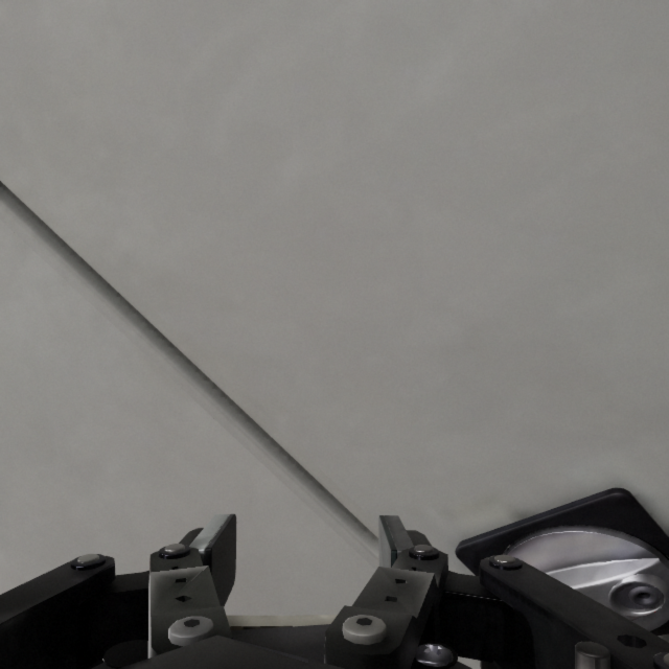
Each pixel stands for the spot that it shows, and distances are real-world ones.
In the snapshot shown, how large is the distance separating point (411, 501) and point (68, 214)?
0.641 feet

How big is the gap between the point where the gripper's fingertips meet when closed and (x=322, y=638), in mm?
85

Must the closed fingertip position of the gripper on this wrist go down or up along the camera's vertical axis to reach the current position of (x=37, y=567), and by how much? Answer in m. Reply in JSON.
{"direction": "down", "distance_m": 0.098}

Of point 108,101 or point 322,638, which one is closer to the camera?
point 322,638

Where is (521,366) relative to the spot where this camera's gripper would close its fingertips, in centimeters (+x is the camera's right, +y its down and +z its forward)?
(7.8, -5.7, 2.6)

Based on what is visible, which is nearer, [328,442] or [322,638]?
[322,638]

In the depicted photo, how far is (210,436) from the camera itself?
27.5cm

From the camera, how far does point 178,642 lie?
0.079m

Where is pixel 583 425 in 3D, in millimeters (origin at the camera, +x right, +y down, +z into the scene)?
(95, 35, 215)

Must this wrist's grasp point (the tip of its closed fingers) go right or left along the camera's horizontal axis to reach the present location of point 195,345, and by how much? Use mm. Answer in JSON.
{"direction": "left", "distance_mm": 53}

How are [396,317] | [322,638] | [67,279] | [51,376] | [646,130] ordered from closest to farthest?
[322,638]
[646,130]
[396,317]
[67,279]
[51,376]

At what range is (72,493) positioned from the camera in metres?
0.338

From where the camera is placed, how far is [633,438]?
212 mm

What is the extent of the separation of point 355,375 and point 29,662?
150mm

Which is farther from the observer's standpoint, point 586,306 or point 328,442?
point 328,442

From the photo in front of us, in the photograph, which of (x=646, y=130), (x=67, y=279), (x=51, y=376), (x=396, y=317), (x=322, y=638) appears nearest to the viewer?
(x=322, y=638)

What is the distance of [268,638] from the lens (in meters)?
0.102

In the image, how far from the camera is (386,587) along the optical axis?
10.5cm

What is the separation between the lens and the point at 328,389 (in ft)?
0.792

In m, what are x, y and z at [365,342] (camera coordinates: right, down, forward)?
(0.012, 0.003, 0.223)

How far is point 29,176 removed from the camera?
0.740 ft

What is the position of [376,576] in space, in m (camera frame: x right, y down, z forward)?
(0.008, 0.048, 0.111)

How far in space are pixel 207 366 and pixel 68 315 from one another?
6.9 centimetres

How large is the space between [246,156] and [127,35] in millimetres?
53

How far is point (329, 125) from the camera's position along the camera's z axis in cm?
18.2

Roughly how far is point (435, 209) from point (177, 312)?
0.119 m

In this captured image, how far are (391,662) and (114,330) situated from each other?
0.213m
